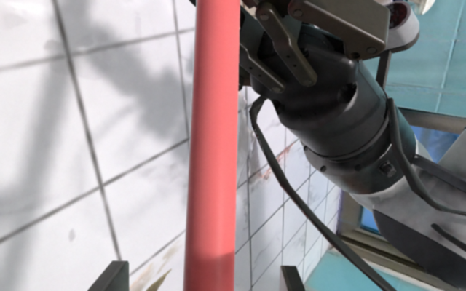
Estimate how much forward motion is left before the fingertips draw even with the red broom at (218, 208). About 1.0 centimeters
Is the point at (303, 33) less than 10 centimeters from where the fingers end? No
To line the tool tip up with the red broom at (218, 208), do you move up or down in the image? Up
